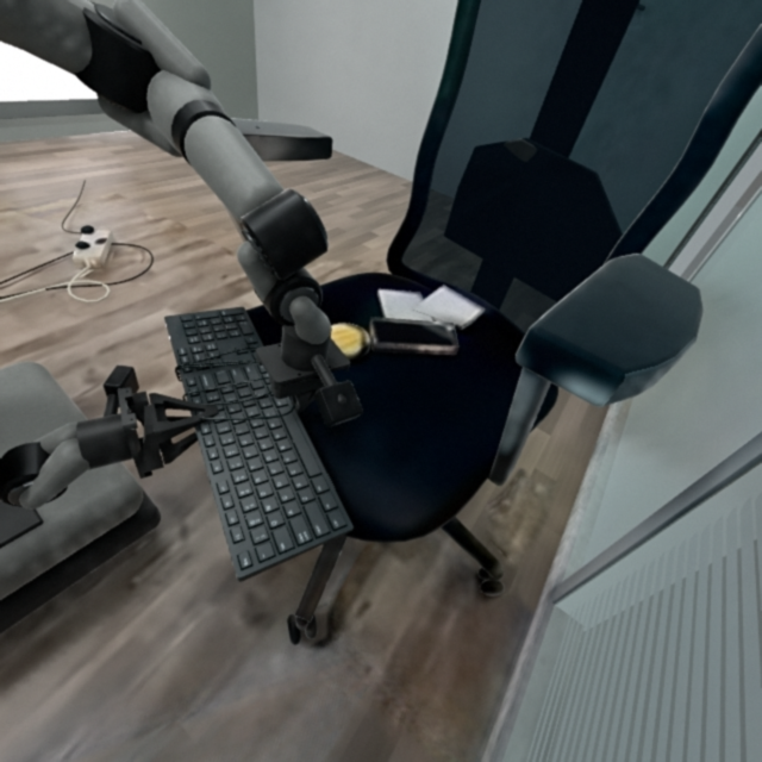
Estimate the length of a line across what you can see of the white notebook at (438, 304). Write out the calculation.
Physical size: about 21.2 cm
Edges: (377, 295), (483, 312)
Apparent size = sqrt((483 - 377)^2 + (312 - 295)^2) = 107 px
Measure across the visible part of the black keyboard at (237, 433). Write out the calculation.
Physical size: about 12.5 cm
Edges: (201, 450), (295, 407)
Apparent size = sqrt((295 - 201)^2 + (450 - 407)^2) = 103 px
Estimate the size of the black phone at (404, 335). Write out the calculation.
Physical size: about 16.1 cm
Edges: (370, 334), (456, 337)
Apparent size = sqrt((456 - 370)^2 + (337 - 334)^2) = 86 px
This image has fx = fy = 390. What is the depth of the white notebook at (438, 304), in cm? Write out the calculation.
Distance from the camera = focal length * physical size / apparent size = 390 * 21.2 / 107 = 77.3 cm
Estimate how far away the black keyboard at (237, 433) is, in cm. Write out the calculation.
Distance from the camera = focal length * physical size / apparent size = 390 * 12.5 / 103 = 47.3 cm
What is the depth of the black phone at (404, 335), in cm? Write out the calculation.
Distance from the camera = focal length * physical size / apparent size = 390 * 16.1 / 86 = 73.0 cm
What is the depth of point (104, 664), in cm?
67.9
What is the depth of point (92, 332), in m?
1.244
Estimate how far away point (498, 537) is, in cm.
97.0
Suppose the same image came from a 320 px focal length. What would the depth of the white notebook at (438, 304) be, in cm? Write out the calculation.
Distance from the camera = focal length * physical size / apparent size = 320 * 21.2 / 107 = 63.4 cm
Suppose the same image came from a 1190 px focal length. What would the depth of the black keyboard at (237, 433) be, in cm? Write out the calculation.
Distance from the camera = focal length * physical size / apparent size = 1190 * 12.5 / 103 = 144.4 cm
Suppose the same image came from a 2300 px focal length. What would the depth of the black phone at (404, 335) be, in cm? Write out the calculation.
Distance from the camera = focal length * physical size / apparent size = 2300 * 16.1 / 86 = 430.6 cm
